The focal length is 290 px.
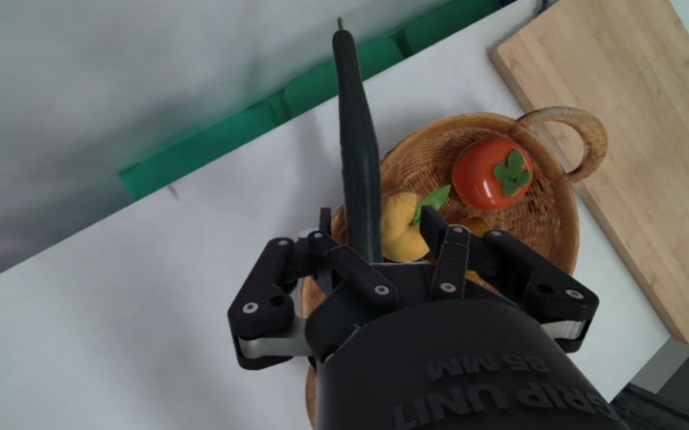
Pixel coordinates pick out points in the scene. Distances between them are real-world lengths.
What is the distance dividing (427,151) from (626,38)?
0.406 metres

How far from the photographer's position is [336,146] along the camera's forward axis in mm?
366

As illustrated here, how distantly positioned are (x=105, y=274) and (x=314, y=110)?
0.292m

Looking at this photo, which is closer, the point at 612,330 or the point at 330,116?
the point at 330,116

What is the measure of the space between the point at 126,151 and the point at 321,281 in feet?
1.644

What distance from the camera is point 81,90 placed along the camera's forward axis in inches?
12.24

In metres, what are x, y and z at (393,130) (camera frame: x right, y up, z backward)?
(0.064, 0.112, -0.386)

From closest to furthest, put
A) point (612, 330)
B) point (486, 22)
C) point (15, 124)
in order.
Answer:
point (15, 124), point (486, 22), point (612, 330)

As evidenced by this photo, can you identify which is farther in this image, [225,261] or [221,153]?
[221,153]

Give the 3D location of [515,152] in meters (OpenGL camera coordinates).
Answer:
(0.191, 0.071, -0.329)

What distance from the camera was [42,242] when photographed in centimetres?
62.4

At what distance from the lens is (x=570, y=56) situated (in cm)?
43.9

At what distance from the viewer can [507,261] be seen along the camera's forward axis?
6.25 inches

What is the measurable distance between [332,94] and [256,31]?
0.212 meters

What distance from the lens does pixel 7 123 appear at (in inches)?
11.61

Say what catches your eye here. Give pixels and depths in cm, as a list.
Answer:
- red orange persimmon (480, 182): 33.0 cm
- dark green cucumber (345, 60): 23.8 cm

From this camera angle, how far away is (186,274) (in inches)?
12.55

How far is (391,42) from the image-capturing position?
0.615 meters
